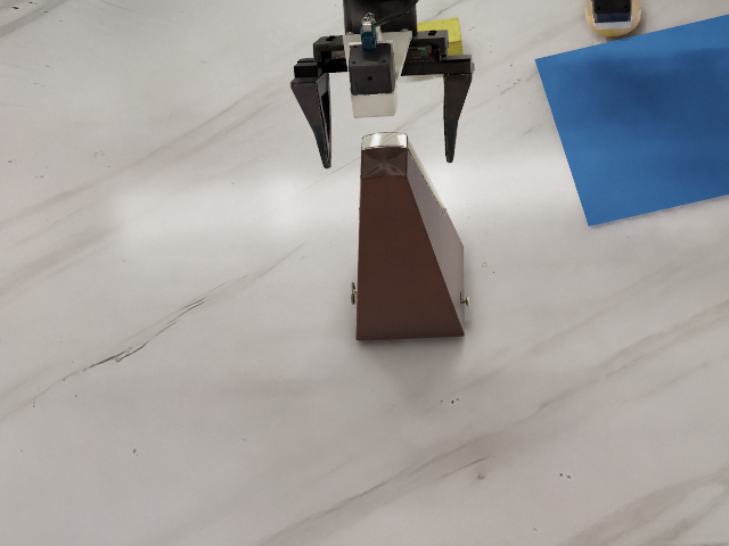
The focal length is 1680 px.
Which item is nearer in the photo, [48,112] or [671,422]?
[671,422]

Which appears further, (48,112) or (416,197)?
(48,112)

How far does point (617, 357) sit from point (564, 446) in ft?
0.31

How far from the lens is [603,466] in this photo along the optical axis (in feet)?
4.43

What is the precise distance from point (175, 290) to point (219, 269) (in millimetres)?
43

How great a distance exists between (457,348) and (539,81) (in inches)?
11.57

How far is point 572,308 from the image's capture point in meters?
1.43

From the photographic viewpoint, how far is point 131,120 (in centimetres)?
160.4

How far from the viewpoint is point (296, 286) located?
1479 mm

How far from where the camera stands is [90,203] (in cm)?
155.7

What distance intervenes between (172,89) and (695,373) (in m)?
0.58

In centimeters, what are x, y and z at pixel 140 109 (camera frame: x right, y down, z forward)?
(-21.5, -15.7, 161.0)

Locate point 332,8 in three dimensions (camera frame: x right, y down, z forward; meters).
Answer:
(-0.032, -0.260, 1.648)

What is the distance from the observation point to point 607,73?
1.56 meters

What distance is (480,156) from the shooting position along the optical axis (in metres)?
1.53

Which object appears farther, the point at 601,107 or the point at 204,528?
the point at 601,107

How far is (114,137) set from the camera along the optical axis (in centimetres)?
159.6
